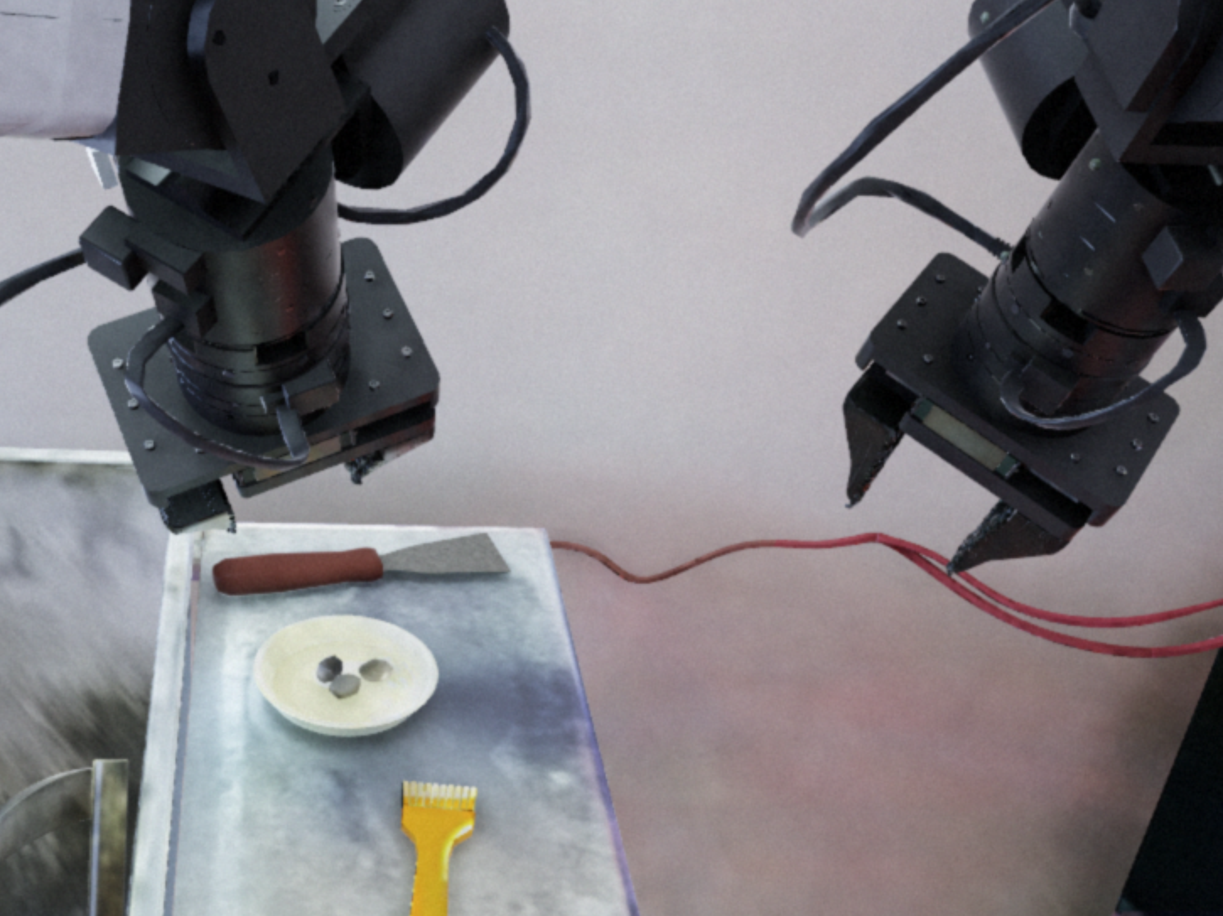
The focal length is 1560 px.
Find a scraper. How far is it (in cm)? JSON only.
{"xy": [297, 574], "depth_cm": 77.8}
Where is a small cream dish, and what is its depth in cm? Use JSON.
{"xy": [410, 662], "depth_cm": 73.0}
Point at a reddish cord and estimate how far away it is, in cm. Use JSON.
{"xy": [1117, 651], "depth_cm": 80.3}
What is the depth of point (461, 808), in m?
0.65
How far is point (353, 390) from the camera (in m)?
0.50
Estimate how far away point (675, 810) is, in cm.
103.9
